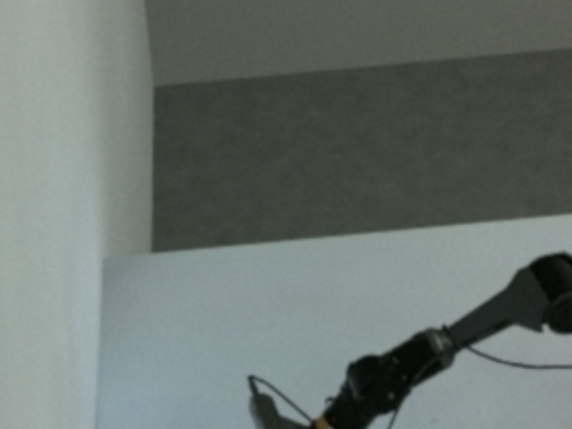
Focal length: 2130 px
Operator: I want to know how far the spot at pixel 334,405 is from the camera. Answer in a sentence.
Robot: The estimated depth of the spot at pixel 334,405 from the camera is 2.65 meters.
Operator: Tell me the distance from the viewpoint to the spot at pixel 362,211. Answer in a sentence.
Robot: The distance between the lens and the spot at pixel 362,211 is 4.55 meters.
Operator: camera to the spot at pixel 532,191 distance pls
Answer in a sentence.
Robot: The spot at pixel 532,191 lies at roughly 4.58 meters from the camera.
